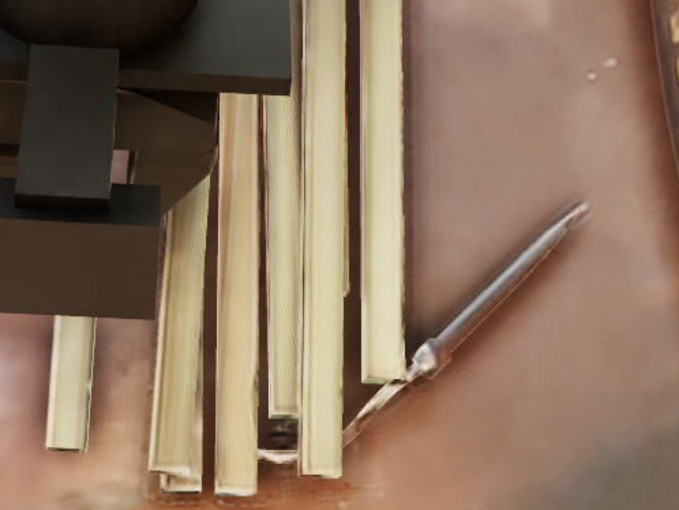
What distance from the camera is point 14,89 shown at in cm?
43.9

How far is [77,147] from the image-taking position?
39.3 cm

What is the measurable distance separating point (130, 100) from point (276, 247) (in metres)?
0.11

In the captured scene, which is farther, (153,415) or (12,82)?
(153,415)

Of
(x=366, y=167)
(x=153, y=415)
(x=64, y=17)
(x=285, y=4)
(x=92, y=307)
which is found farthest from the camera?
(x=366, y=167)

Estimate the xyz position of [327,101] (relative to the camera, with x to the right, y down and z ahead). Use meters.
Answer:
(-0.003, -0.046, 0.541)

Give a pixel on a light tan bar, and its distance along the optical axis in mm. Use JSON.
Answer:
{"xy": [242, 157], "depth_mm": 547}

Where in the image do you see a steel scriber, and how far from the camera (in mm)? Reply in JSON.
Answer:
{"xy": [420, 364], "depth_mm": 544}

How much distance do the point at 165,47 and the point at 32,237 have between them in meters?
0.08

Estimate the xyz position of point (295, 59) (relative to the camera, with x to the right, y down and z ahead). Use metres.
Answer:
(-0.014, -0.060, 0.555)

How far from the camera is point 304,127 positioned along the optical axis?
1.770 feet

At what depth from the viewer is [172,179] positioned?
466mm

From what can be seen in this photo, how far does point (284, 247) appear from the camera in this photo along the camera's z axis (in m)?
0.54

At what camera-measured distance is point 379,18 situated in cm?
56.1

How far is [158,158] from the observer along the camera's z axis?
0.46 metres

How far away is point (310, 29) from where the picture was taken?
545 millimetres

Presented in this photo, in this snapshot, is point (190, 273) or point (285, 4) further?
point (190, 273)

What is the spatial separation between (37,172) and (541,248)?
0.21m

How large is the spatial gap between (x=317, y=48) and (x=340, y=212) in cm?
5.1
